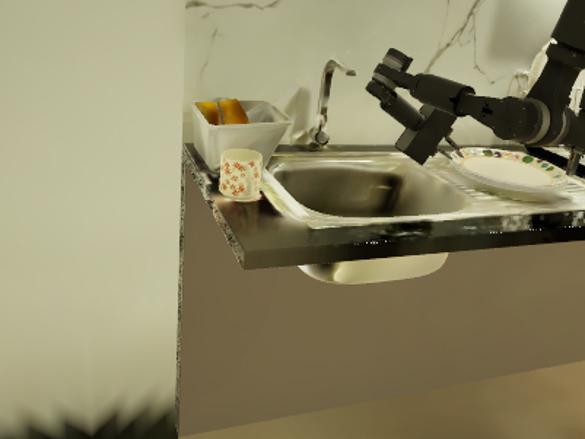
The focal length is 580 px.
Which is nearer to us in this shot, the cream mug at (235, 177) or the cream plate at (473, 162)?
cream mug
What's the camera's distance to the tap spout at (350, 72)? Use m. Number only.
1.31
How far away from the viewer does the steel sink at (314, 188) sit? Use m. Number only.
1.48
